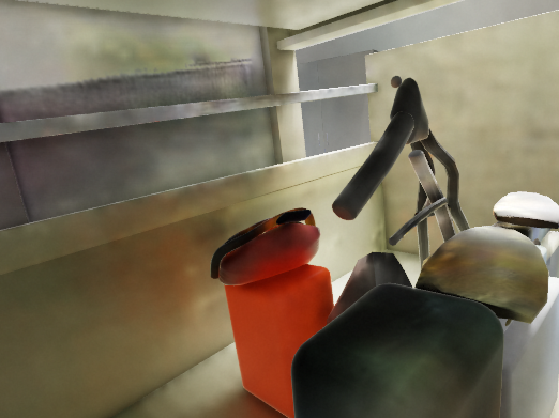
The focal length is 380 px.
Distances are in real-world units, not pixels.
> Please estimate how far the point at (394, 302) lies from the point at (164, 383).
26.4 cm
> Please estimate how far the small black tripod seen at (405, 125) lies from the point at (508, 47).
26.3 cm
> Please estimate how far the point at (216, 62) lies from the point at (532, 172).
37.3 cm
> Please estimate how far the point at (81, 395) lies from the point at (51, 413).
2.2 cm
